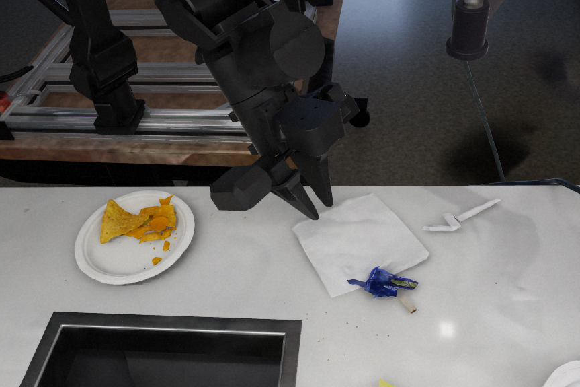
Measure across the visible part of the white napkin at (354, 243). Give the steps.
Real size ≈ 12.2 cm
Endpoints: (311, 263), (402, 222)
Size in the image = √((402 − 311)² + (263 − 222)²) = 100 px
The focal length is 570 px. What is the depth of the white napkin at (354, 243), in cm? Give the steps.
Distance from the camera = focal length × real size / size in the image = 570 × 12.2 / 100 = 69.5 cm
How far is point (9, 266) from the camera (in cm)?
71.3
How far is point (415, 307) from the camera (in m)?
0.601
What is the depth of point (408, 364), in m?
0.563
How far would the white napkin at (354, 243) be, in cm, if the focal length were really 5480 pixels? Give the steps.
Distance from the camera = focal length × real size / size in the image = 5480 × 12.2 / 100 = 668.6 cm
